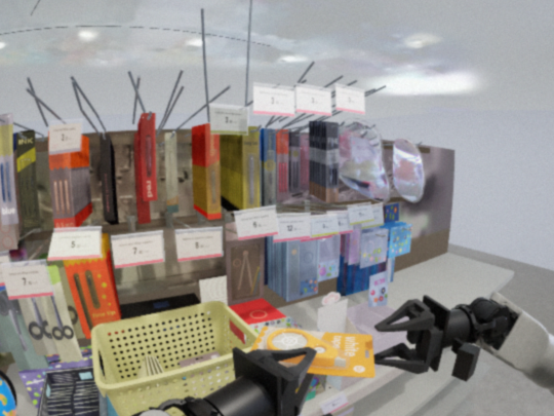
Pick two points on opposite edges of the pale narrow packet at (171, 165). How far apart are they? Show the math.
Actual size: about 17.4 cm
Endpoints: (170, 132), (173, 212)
Size in pixels = sqrt((173 - 170)^2 + (212 - 132)^2) = 80 px
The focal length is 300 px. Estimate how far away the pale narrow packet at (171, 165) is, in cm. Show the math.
Distance from the camera = focal length * actual size / size in pixels = 300 * 17.4 / 80 = 65.2 cm
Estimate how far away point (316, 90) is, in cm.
55.9
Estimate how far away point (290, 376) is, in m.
0.273
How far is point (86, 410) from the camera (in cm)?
43.7
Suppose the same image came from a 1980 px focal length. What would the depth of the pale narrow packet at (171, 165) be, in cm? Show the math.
Distance from the camera = focal length * actual size / size in pixels = 1980 * 17.4 / 80 = 430.6 cm
